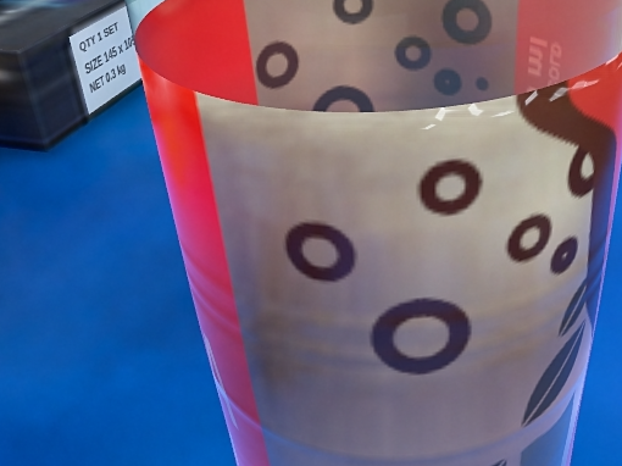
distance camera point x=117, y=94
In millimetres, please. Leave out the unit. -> 464
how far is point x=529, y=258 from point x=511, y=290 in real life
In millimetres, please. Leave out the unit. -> 5
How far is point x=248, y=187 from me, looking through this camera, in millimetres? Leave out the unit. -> 89
